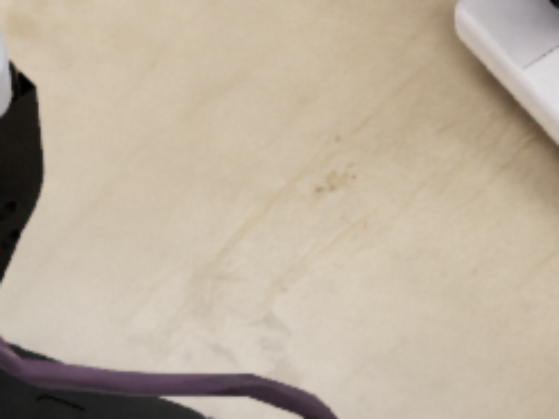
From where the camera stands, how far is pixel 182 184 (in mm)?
1203

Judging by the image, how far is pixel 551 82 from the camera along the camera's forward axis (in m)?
1.19

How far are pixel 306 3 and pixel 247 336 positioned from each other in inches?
5.03

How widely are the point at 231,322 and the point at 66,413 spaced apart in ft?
0.24

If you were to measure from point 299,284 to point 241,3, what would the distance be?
4.32 inches

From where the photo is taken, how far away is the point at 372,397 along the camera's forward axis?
1.16 meters

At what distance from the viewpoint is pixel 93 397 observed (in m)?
1.13

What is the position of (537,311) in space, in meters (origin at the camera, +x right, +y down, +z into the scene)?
(0.079, 0.031, 1.173)

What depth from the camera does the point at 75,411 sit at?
1.12 m

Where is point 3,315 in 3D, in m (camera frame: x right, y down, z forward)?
(-0.084, 0.033, 1.177)

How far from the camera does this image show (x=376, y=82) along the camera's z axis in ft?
4.01

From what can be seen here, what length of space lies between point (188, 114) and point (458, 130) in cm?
8.5

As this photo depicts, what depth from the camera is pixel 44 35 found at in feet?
4.06

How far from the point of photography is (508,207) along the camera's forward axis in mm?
1195

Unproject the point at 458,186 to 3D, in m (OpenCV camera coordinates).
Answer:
(0.056, -0.007, 1.200)

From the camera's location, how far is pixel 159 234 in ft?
3.91
